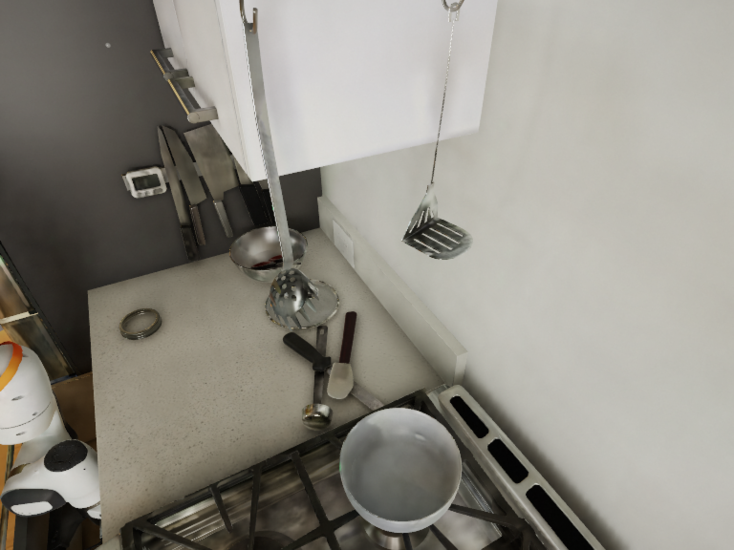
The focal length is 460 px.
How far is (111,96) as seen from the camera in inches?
37.37

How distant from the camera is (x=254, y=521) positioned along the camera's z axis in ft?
2.204

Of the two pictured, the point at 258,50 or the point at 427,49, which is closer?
the point at 258,50

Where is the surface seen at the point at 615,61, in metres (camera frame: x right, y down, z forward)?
(0.236, -0.203, 0.437)

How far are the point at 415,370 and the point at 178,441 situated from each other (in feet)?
1.520

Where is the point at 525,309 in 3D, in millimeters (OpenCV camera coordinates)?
(228, 50, 665)

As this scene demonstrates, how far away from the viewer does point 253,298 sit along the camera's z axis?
1126 millimetres

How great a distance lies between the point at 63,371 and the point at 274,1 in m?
1.246

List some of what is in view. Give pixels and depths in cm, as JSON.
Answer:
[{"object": "grey bowl", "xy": [400, 444], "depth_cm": 75.7}, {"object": "silver ring", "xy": [133, 337], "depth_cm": 101.6}, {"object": "cabinet door", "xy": [204, 75], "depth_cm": 60.8}, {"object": "knife", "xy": [177, 190], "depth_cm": 110.6}, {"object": "slotted spatula", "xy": [415, 233], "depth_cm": 61.4}]

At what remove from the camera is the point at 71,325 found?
46.73 inches

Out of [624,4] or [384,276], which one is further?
[384,276]

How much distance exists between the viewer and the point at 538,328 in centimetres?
65.1

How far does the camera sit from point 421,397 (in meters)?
0.836

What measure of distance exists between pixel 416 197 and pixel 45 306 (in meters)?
0.946

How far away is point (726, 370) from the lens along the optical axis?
42.8 cm

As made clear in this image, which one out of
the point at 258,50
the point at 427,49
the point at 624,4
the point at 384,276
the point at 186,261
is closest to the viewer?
the point at 258,50

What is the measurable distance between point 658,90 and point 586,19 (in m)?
0.105

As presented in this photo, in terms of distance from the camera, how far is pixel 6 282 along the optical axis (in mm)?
1077
